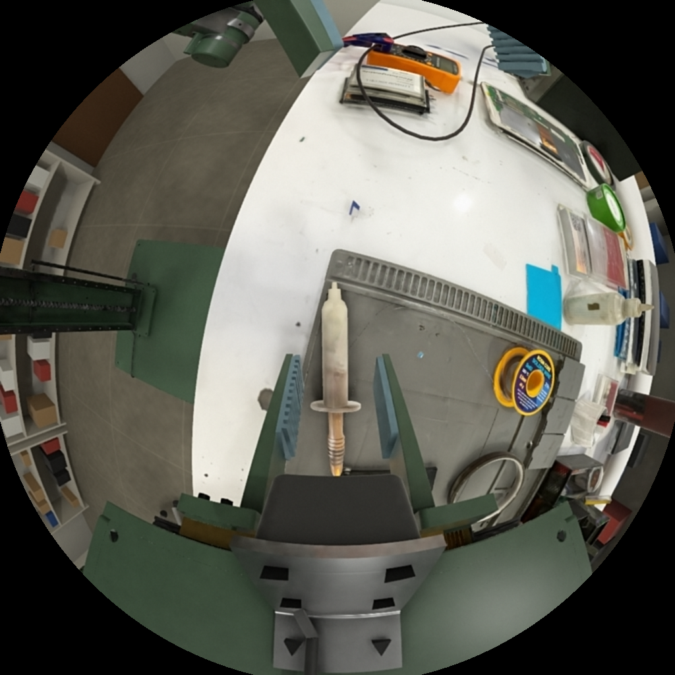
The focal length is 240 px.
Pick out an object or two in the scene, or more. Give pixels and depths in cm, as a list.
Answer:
- pale syringe (332, 388): 15.8 cm
- flat rectangular packet (595, 258): 14.6 cm
- yellow solder wire spool (519, 372): 14.7 cm
- blue sheet (546, 289): 17.3 cm
- opened tablet (496, 118): 14.5 cm

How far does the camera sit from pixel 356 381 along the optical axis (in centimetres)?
17.7

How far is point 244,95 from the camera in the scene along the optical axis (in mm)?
851

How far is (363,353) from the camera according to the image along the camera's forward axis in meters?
0.175

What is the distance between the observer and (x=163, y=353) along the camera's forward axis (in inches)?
25.99

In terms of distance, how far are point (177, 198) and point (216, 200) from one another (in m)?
0.263

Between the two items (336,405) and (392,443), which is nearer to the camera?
(392,443)

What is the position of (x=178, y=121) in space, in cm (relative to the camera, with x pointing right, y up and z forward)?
(-104.7, 141.9, 85.5)

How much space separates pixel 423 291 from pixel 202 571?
197 mm

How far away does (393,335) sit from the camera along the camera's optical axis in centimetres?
17.5

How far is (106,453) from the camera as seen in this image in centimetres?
94.4

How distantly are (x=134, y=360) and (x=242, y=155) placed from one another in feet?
3.424

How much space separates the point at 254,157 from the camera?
0.875 metres

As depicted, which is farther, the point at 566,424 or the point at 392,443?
the point at 566,424

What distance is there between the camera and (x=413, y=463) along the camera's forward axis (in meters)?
0.070

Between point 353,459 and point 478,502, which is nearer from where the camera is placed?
point 478,502

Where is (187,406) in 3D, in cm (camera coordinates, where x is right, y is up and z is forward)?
(-69.0, -31.7, 92.3)

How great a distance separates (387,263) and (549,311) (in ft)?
0.585
